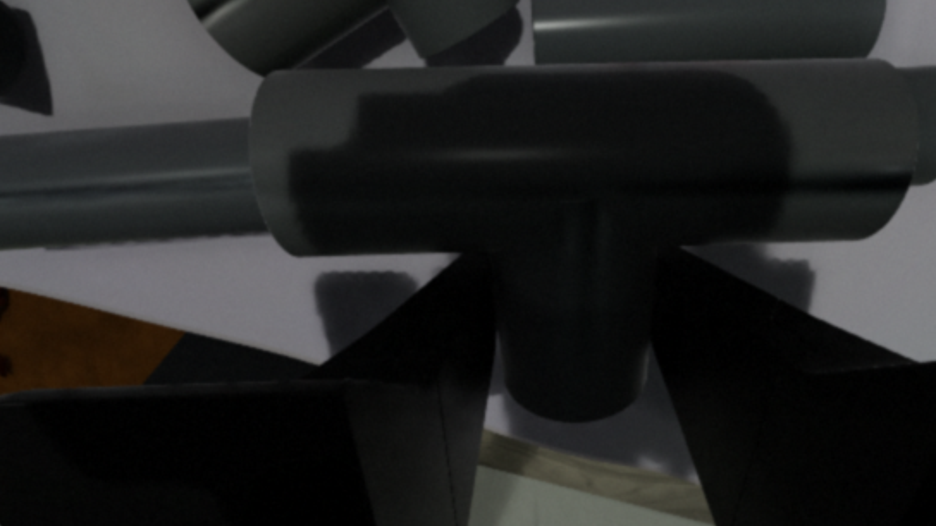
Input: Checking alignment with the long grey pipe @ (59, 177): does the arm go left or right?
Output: Left
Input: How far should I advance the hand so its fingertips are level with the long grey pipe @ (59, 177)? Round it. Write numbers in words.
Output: Five centimetres
